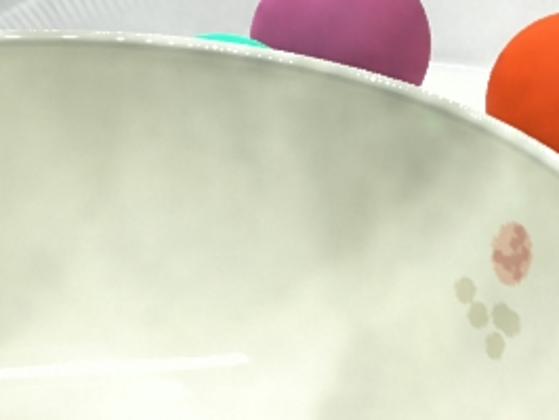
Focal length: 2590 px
For this image, determine the depth of the spot at (427, 320).
A) 421.3cm
B) 41.5cm
C) 194.6cm
D) 89.9cm
B) 41.5cm
How far is the spot at (291, 183) from where the picture was taken?
A) 67.1cm
B) 42.9cm
B) 42.9cm
Under 30cm from the camera, the spot at (400, 246)?
A) Yes
B) No
B) No
